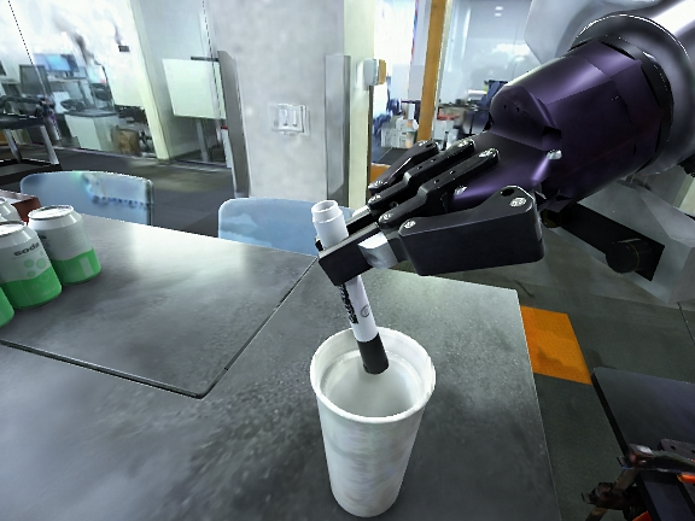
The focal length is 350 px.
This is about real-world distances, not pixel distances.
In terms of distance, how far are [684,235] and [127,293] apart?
67.7cm

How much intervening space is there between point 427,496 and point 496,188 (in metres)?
0.292

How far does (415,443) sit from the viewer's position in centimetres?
35.7

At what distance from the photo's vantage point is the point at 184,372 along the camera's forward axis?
44.1cm

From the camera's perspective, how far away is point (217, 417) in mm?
385

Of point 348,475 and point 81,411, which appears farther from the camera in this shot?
point 81,411

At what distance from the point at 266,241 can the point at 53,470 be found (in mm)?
894

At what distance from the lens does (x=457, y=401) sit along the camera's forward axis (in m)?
0.402

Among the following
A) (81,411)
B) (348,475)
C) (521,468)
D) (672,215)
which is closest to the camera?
(672,215)

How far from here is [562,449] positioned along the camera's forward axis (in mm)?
1351

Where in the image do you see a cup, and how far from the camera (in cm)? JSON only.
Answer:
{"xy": [350, 419], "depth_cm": 21.8}

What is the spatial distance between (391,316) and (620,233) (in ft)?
1.194

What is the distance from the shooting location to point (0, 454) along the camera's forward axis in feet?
1.157

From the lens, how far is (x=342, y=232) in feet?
0.614

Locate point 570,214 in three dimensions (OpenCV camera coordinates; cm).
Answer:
(15.9, -3.3, 23.9)

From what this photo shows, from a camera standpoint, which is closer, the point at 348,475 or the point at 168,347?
the point at 348,475

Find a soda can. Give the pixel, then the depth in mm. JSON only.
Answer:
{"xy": [28, 256], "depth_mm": 517}

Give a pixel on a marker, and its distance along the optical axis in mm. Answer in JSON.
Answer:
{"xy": [363, 318], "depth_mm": 217}

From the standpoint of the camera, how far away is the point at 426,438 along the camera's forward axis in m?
0.362

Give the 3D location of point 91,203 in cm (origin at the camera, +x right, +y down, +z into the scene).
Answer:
(-96.7, -21.6, 137.5)
